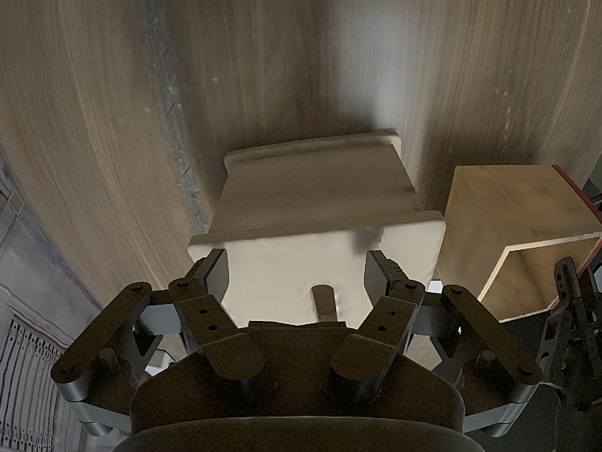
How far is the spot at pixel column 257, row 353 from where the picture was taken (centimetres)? I'd say 6.2 centimetres.
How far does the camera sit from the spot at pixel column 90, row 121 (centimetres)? Close to 21.4 centimetres.
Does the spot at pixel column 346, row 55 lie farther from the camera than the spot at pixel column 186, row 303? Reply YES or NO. YES.
